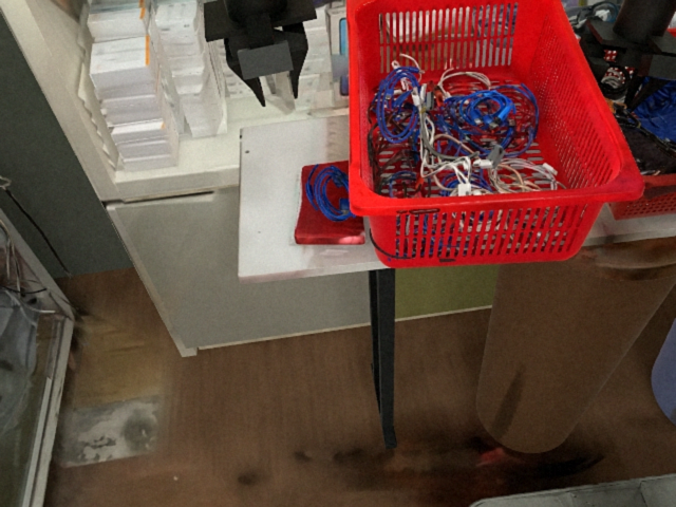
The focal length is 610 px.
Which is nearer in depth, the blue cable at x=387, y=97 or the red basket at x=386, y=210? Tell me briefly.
Closer: the red basket
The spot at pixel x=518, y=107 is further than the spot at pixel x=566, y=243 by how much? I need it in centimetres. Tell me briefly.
About 19.8 cm.
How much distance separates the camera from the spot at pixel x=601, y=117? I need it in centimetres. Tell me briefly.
Estimated at 65.2 cm.
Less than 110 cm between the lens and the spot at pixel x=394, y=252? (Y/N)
Y
